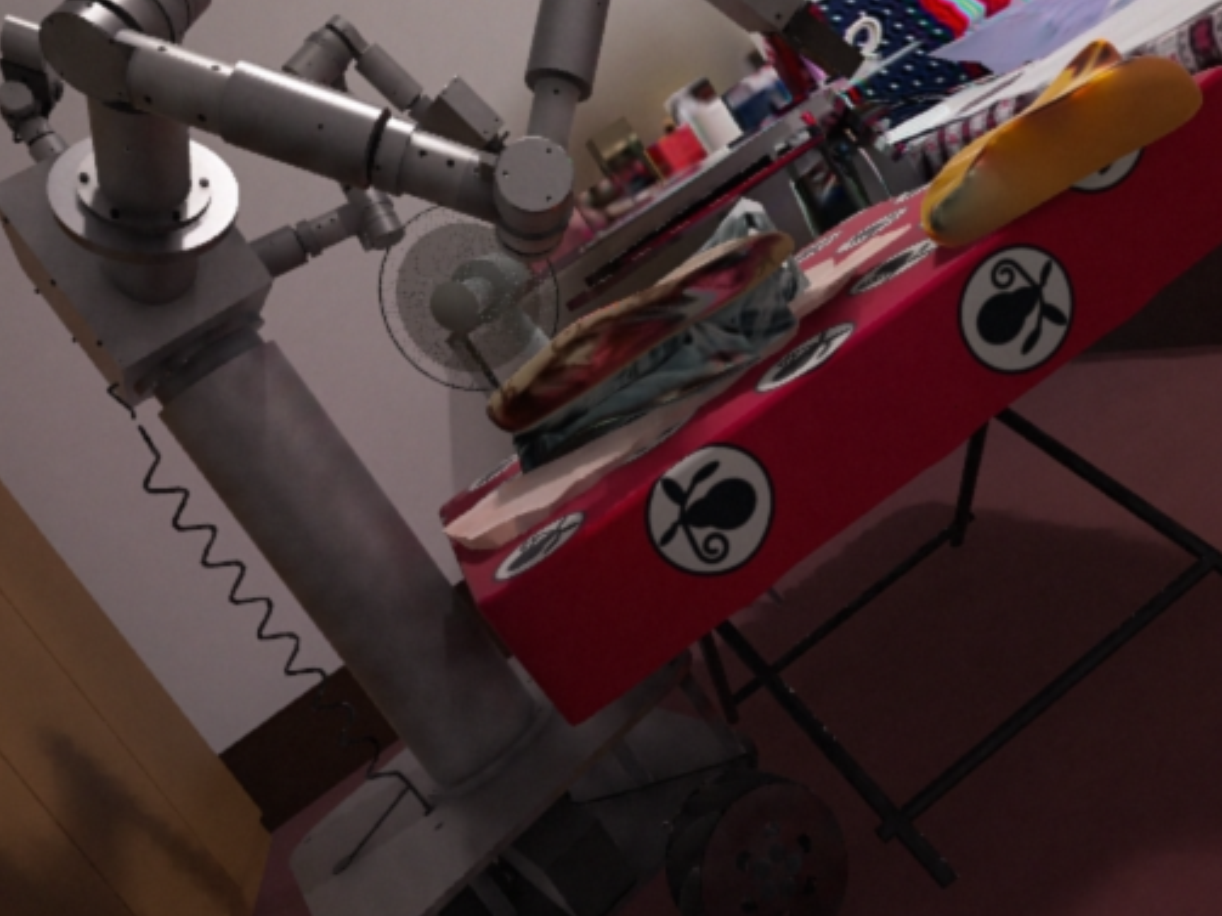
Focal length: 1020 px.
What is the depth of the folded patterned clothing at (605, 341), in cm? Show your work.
True size ~ 35.0 cm
Endpoints: (488, 415), (781, 232)
Size in pixels = sqrt((781 - 488)**2 + (415 - 232)**2) = 345 px
Distance = focal length * true size / size in pixels = 1020 * 35.0 / 345 = 103.5 cm
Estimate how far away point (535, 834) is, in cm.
112.0
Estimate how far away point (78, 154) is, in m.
0.969
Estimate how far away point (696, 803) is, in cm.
106.2
